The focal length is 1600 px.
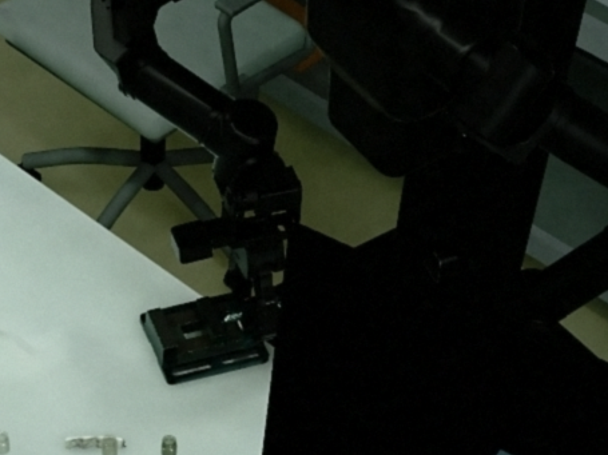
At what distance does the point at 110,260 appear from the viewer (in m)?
2.394

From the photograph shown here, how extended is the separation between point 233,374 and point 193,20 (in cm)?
110.8

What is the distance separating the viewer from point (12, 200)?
8.113ft

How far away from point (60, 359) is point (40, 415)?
0.105m

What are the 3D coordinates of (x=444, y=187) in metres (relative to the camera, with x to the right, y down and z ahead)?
(0.221, -0.063, 2.543)

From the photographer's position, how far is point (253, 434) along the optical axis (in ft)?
7.136

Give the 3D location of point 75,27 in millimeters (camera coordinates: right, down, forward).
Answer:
(-444, -390, 3107)

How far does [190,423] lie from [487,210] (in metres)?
0.657

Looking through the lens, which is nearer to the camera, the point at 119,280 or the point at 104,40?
the point at 104,40

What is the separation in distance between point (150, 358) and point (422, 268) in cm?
60.5

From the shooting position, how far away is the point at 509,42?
6.647 feet

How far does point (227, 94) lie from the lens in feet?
10.011

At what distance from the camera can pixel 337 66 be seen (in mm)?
2273

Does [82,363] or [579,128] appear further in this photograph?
[82,363]

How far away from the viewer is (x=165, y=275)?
2.381 m

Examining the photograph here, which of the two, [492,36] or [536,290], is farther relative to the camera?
[536,290]

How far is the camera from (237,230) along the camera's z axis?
2170mm

